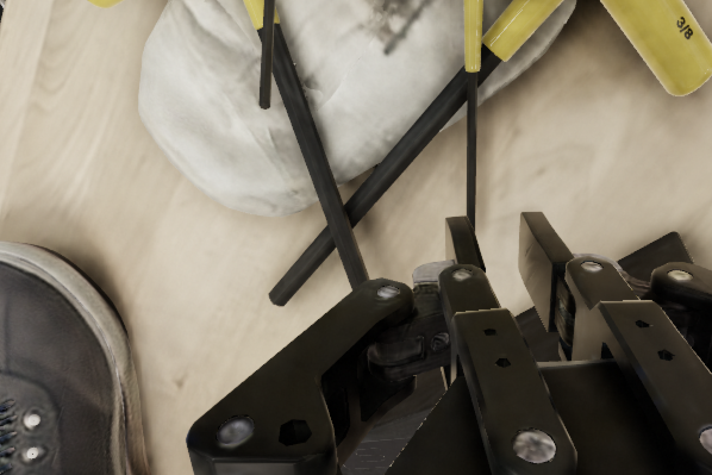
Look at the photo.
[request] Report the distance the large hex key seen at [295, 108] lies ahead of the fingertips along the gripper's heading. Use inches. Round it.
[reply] 2in
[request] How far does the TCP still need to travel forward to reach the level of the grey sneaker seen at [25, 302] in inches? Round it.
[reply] 2in
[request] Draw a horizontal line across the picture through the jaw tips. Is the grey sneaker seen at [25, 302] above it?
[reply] No
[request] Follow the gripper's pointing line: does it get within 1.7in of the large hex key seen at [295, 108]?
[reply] No
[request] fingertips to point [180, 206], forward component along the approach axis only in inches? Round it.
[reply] 3in
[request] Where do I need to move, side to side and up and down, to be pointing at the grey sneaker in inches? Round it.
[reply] 8in left and 2in down
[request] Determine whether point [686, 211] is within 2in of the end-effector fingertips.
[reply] No
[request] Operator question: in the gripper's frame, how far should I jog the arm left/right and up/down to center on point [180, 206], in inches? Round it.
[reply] 5in left and 1in down
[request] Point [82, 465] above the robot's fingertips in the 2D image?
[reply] No
